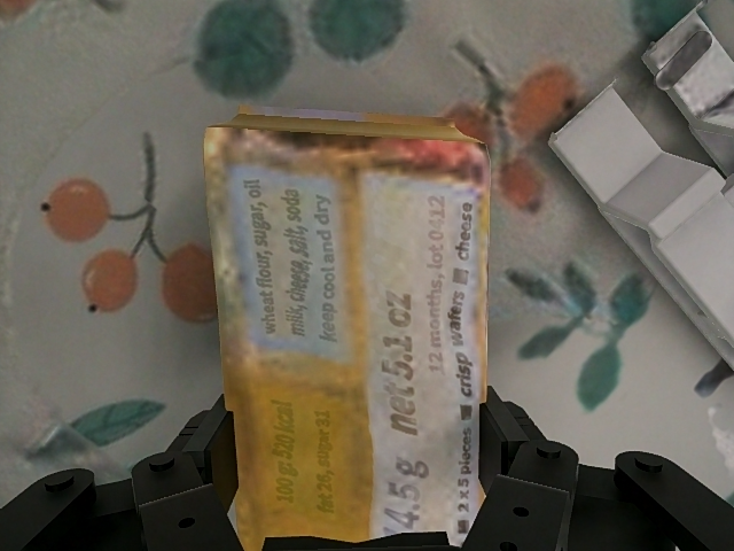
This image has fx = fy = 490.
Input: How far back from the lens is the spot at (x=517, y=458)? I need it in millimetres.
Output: The depth is 102 mm.
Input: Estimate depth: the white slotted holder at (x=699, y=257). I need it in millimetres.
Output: Close to 158 mm.
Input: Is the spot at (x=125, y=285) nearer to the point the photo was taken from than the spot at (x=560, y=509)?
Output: No
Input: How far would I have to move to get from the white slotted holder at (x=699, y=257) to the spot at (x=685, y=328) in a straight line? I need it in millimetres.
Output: Close to 38 mm.
